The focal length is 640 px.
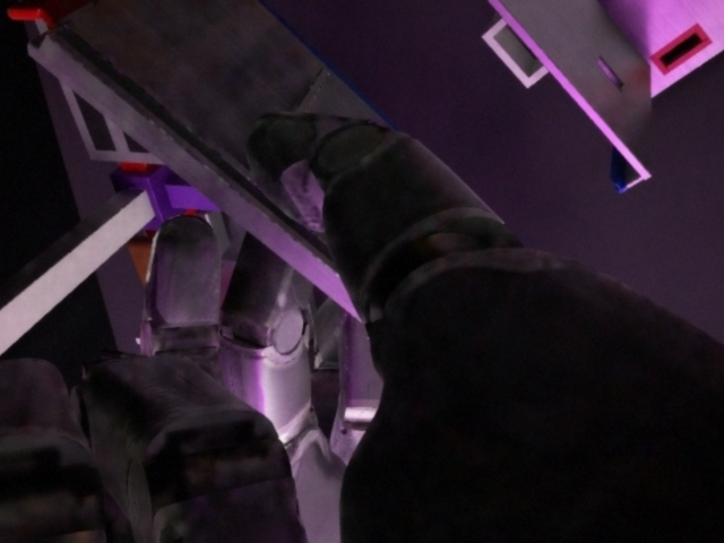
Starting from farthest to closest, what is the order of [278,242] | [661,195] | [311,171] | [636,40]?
[661,195]
[636,40]
[278,242]
[311,171]

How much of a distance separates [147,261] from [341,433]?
0.19 meters

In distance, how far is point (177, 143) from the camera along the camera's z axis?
0.417 feet

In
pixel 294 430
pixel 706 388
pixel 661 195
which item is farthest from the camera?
pixel 661 195

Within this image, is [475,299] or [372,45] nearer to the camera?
[475,299]

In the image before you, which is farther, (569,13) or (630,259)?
(630,259)

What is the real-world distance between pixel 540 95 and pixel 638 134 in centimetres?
9.9

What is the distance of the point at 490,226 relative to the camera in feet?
0.26

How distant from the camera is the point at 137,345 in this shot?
0.52 meters

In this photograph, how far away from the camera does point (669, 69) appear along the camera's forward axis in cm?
25.7

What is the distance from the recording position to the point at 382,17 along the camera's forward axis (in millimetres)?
296

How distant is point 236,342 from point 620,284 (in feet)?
0.36

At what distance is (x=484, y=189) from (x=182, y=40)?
0.21 meters

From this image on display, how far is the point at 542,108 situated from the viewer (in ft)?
0.97

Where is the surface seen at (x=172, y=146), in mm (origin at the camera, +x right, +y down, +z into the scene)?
(-38, -25, 128)

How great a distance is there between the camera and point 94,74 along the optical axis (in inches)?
4.77

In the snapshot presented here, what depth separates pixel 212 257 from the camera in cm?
13.3

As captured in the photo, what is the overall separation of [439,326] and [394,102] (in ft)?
0.89

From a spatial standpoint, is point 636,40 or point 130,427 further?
point 636,40

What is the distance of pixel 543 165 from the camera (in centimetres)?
31.3

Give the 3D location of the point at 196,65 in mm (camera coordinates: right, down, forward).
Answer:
(-39, -49, 151)

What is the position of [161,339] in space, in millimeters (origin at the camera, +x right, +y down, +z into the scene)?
(-42, 14, 135)

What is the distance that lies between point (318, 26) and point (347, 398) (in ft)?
0.63
